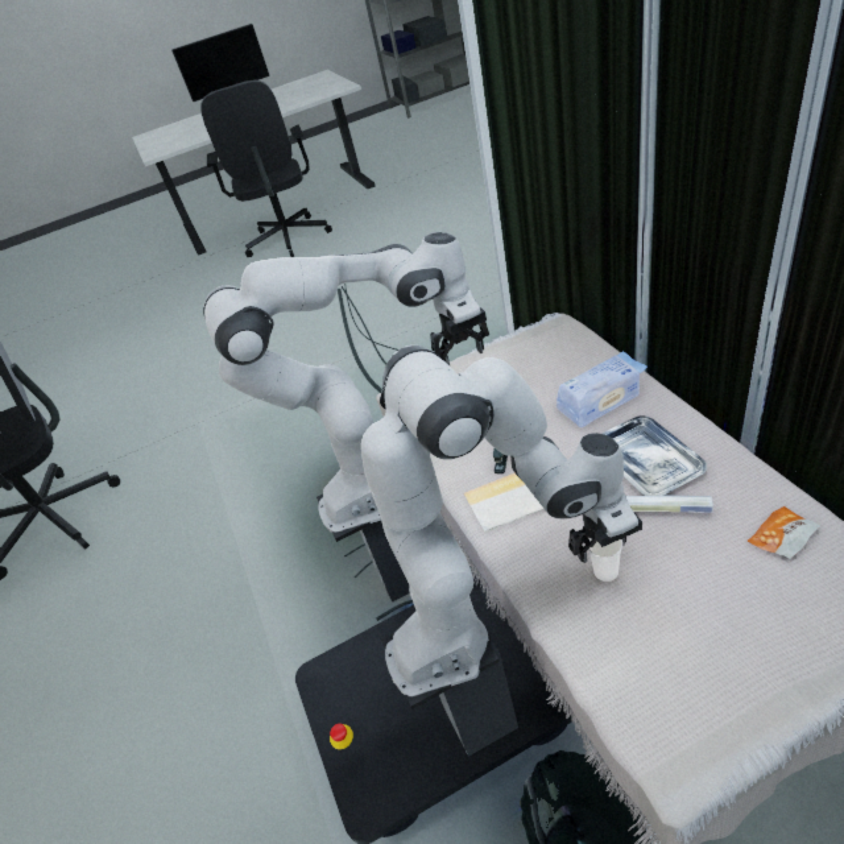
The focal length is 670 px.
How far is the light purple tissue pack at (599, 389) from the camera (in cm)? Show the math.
Real span ≈ 26.0 cm
Opposite edges: (561, 411), (644, 364)
Apparent span = √((644 - 561)² + (411 - 364)²) = 95 px
Distance from the camera = focal length · real span / apparent span = 670 · 26.0 / 95 = 183.4 cm
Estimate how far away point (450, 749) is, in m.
1.825
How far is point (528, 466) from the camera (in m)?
1.294
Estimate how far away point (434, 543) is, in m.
1.151
